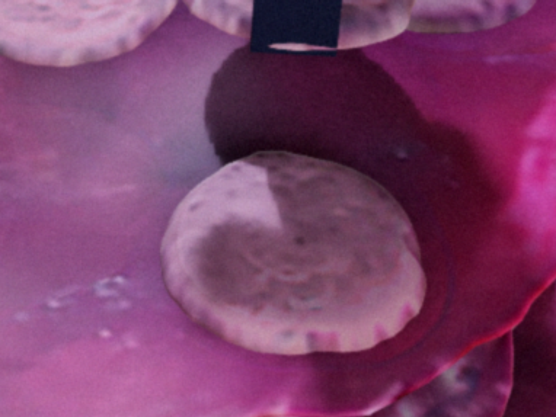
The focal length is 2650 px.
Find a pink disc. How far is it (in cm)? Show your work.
Location: (280, 236)
Opposite edges: (160, 252), (420, 252)
Apparent size = 420 − 160 = 260 px
Real size ≈ 7.9 cm
Depth = focal length × real size ÷ apparent size = 2650 × 7.9 ÷ 260 = 80.5 cm
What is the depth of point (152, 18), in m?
0.881
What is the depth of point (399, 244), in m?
0.803
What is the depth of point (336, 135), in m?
0.847
